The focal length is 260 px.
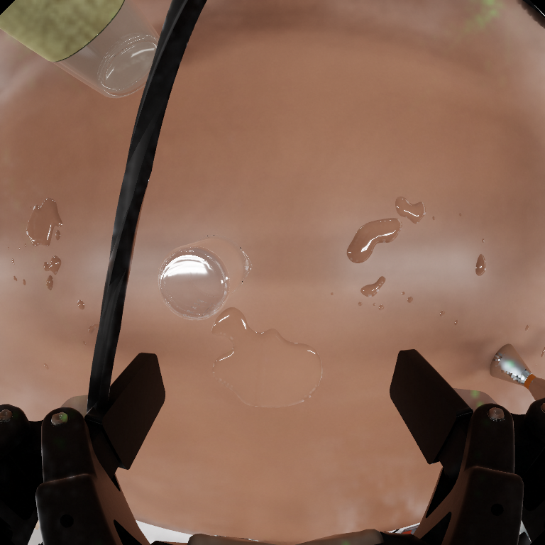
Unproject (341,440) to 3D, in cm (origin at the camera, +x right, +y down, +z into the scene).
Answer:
(7.3, 17.7, 22.6)

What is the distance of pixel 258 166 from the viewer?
178 millimetres

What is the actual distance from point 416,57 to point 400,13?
63 millimetres

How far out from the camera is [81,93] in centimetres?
16.2

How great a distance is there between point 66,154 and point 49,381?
0.913 ft

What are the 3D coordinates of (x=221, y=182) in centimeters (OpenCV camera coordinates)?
(-3.7, -6.6, 18.1)

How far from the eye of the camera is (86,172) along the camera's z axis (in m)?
0.179

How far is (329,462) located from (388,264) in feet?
0.749

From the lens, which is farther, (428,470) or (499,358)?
(428,470)

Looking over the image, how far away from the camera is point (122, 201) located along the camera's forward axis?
0.153ft

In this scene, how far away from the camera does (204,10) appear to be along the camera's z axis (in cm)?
14.6

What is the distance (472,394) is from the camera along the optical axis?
5.4cm

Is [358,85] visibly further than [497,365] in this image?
No

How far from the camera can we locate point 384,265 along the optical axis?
190 millimetres

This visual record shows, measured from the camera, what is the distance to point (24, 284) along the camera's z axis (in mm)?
201

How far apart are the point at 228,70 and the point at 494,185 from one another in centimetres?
26.0

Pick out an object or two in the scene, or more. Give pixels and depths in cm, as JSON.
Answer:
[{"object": "small clear glass", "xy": [187, 286], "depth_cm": 13.4}, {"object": "silver metal jigger", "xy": [515, 367], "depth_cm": 17.6}]

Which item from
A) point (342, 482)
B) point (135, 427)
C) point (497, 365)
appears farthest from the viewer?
point (342, 482)
